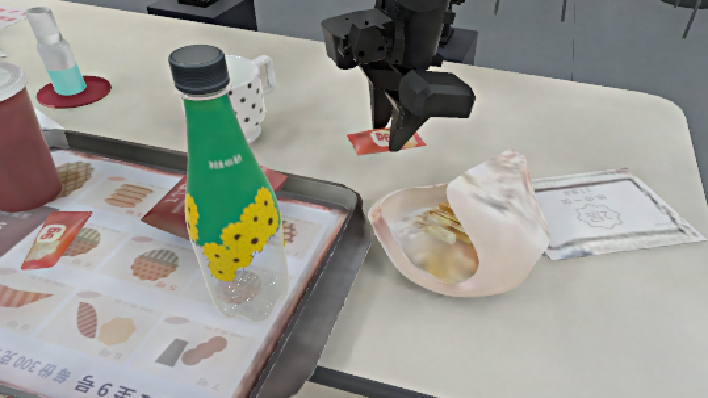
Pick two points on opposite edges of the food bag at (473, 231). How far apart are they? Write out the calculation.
Real span ≈ 14.2 cm
Opposite edges: (392, 262), (539, 207)
Span in the image = √((539 − 392)² + (262 − 207)²) = 157 px
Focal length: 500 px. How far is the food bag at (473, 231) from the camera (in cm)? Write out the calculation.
Distance from the camera = focal length × real span / span in the image = 500 × 14.2 / 157 = 45.2 cm
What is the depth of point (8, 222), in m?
0.48
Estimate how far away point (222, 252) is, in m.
0.34
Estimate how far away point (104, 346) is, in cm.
38.9
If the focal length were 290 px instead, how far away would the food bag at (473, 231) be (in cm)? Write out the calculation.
Distance from the camera = focal length × real span / span in the image = 290 × 14.2 / 157 = 26.2 cm
